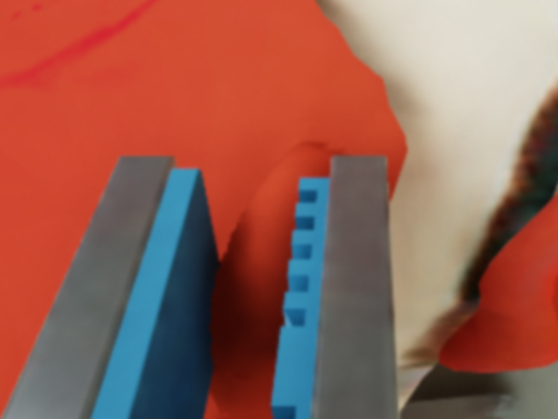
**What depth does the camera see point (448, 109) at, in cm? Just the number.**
12

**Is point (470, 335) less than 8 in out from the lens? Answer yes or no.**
Yes

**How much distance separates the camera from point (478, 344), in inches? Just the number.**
5

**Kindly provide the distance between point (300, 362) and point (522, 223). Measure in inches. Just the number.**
3

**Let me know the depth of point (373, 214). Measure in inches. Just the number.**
3

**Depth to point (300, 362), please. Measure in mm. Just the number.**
65

